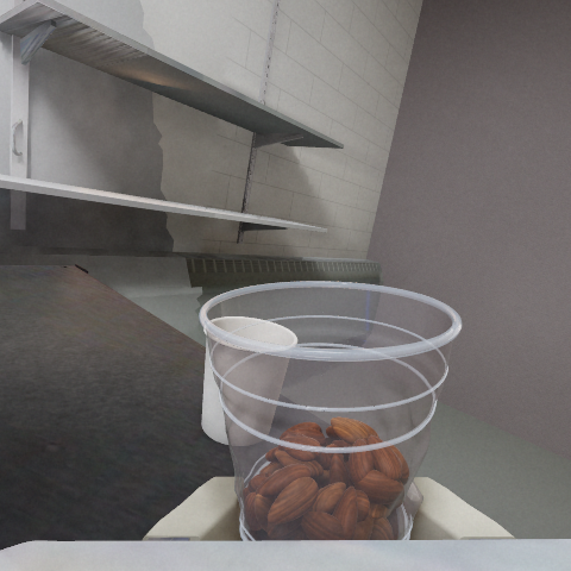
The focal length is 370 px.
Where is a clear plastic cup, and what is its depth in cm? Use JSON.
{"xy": [321, 462], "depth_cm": 10.7}
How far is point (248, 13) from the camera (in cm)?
135.8
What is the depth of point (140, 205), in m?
0.919
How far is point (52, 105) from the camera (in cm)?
98.0
